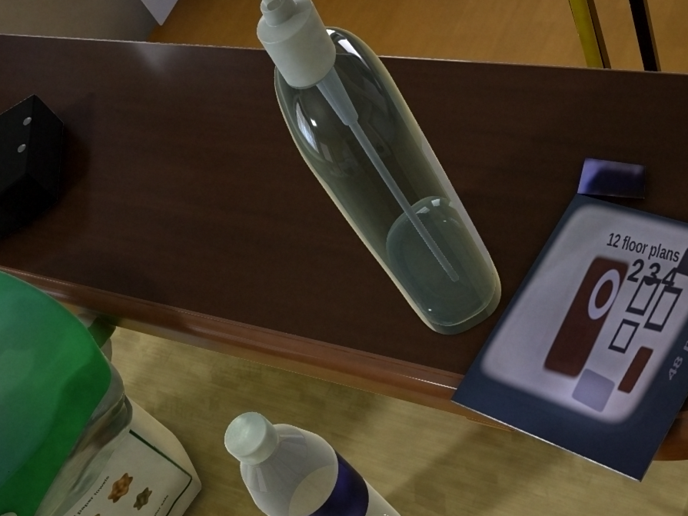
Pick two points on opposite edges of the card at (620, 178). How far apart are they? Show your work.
True span ≈ 4.4 cm
Edge pixels: (581, 175), (644, 181)
Apparent span = sqrt((644 - 581)^2 + (181 - 175)^2) = 63 px
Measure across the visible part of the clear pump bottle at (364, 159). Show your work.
True span ≈ 6.1 cm
Edge pixels: (321, 184), (420, 128)
Apparent span = sqrt((420 - 321)^2 + (184 - 128)^2) = 114 px
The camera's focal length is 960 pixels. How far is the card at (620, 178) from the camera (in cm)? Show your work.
Depth = focal length * true span / apparent span = 960 * 4.4 / 63 = 67.0 cm
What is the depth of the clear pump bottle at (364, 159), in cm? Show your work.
Depth = focal length * true span / apparent span = 960 * 6.1 / 114 = 51.4 cm
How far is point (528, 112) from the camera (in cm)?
69.5
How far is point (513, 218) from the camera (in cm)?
65.5
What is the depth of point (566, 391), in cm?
57.6
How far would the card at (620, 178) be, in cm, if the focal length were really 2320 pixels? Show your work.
Depth = focal length * true span / apparent span = 2320 * 4.4 / 63 = 162.0 cm
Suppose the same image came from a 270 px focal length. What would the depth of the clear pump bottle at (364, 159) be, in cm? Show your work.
Depth = focal length * true span / apparent span = 270 * 6.1 / 114 = 14.4 cm
